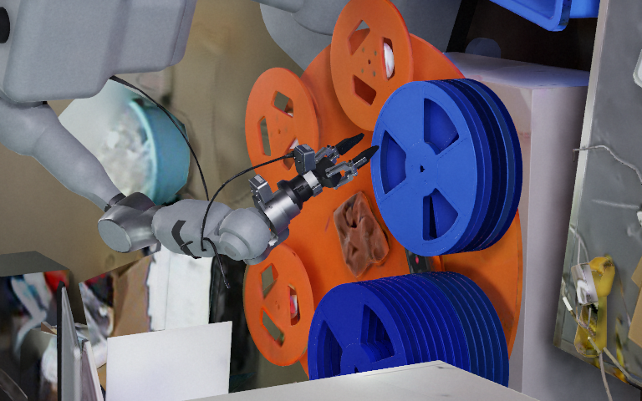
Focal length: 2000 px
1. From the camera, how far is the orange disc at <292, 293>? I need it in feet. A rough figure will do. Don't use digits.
fourteen feet
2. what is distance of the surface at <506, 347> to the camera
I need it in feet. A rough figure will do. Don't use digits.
twelve feet
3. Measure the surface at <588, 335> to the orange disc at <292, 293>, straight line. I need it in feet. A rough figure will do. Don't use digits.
three feet
